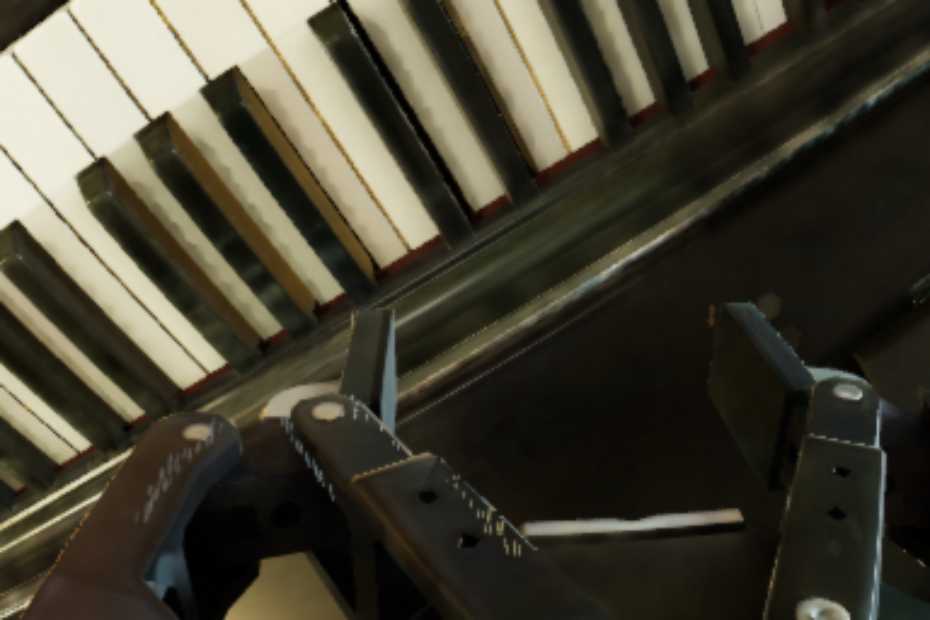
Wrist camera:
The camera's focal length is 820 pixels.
Does reaching the spot at pixel <243, 400> mean moving the hand left or right? -> left
How far does the TCP still need to travel forward to reach the level of the spot at pixel <243, 400>? I need it in cm. Just the number. -> 11.4
which way in the cam pic up or down so the jaws face the spot at pixel <458, 127> -> up
L/R offset to the spot at pixel <458, 127> from the tips? I need it in cm. -> 1.5 to the left
Tell me how much farther the gripper must advance to line up with the spot at pixel <458, 127>. I need it in cm. Just the number. -> 13.2
